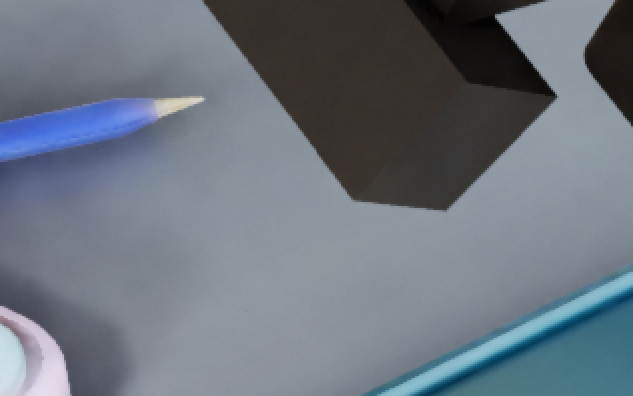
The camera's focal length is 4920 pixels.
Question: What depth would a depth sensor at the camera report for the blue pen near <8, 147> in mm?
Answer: 928 millimetres

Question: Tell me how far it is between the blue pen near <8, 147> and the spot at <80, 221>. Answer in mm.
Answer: 20 millimetres

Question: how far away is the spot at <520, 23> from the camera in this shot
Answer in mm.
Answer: 948 millimetres

